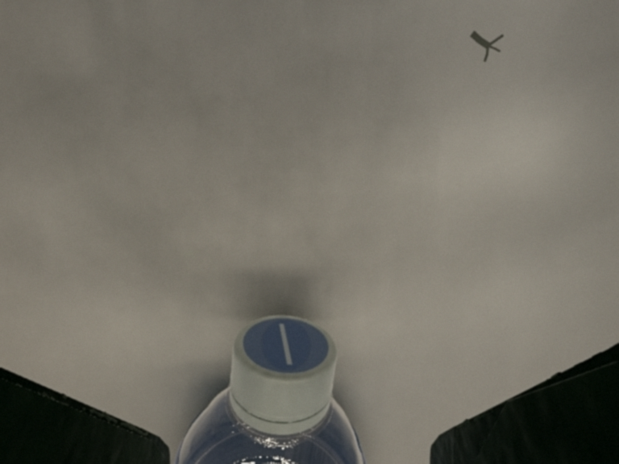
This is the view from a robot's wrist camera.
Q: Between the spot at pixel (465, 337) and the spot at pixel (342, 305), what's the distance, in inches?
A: 2.1 in
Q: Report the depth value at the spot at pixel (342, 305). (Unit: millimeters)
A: 145 mm
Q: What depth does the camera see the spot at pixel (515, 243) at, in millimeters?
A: 138 mm
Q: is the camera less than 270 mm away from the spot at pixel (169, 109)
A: yes
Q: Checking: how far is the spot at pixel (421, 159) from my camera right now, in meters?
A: 0.126 m
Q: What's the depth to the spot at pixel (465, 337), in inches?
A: 6.0 in
